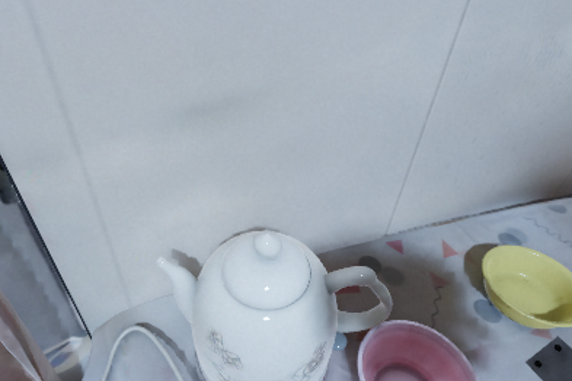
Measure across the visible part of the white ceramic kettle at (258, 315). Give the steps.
Physical span ≈ 18.0 cm
Edges: (195, 344), (368, 267)
Span in the image = √((368 − 195)² + (344 − 267)²) = 189 px
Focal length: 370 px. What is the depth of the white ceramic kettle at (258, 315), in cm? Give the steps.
Distance from the camera = focal length × physical span ÷ span in the image = 370 × 18.0 ÷ 189 = 35.2 cm
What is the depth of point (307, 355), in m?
0.332
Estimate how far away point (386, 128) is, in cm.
45.5
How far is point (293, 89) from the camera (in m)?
0.375
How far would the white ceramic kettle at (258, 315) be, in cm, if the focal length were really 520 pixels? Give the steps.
Distance from the camera = focal length × physical span ÷ span in the image = 520 × 18.0 ÷ 189 = 49.5 cm
